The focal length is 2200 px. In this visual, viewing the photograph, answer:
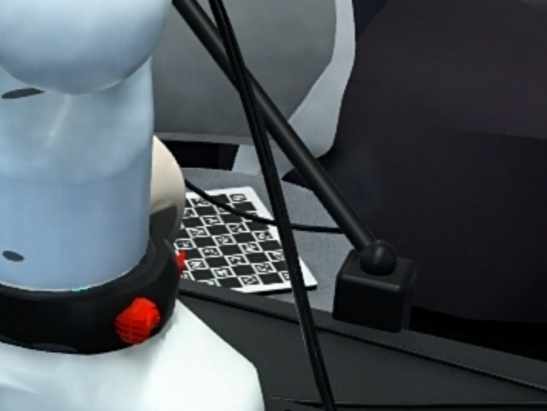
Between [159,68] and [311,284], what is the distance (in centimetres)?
28.6

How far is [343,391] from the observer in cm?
148.3

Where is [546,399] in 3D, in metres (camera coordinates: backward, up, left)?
(-1.494, -0.131, -0.184)

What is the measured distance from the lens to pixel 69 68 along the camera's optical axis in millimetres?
1058

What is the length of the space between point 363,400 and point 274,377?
6.3 cm

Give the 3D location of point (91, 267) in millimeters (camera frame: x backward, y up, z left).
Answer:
(-1201, -34, 100)

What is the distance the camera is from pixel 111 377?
1.219 meters

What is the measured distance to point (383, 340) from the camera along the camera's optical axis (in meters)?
1.532

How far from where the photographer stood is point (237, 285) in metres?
2.031

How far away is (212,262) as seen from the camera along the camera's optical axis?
2.066m

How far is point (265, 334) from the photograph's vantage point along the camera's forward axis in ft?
5.040

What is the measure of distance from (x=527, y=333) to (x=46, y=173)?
5.759ft

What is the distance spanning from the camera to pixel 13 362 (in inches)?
48.05

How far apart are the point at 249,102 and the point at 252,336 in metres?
0.350

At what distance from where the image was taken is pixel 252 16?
2.145 meters

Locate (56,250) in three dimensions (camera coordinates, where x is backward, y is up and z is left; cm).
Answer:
(-118.9, -2.4, 11.8)
